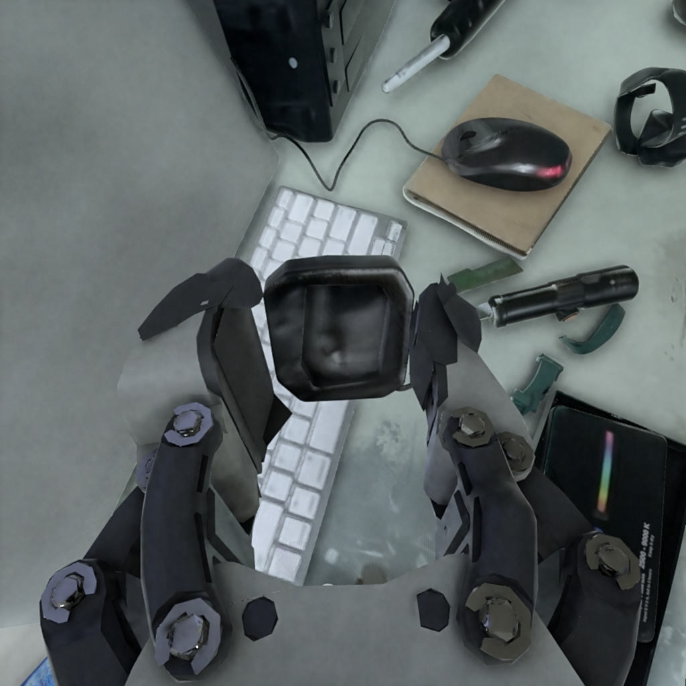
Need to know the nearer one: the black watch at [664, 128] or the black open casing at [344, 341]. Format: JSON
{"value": "black open casing"}
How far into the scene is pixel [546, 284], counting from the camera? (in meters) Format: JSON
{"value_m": 0.309}
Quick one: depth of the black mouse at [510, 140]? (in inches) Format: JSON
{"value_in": 12.9}
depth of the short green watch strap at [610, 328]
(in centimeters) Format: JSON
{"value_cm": 31.3}
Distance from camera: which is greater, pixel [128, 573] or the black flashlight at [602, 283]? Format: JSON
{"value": "black flashlight at [602, 283]"}
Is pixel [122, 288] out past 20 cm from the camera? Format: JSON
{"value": true}
